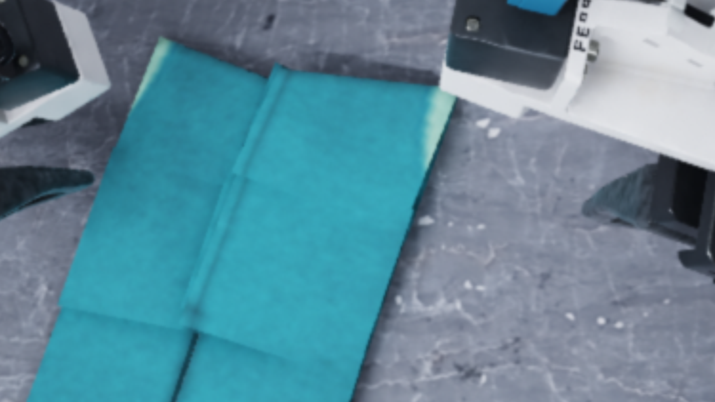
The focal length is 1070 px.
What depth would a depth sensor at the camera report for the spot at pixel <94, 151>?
I'd say 55.1 centimetres.
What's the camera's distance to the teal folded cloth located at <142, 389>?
Approximately 47.6 centimetres.
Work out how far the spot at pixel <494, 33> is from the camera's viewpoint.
26.0 centimetres or so.
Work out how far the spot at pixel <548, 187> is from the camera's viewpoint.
Depth: 47.0 centimetres.
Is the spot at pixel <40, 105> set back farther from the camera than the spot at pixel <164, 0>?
no
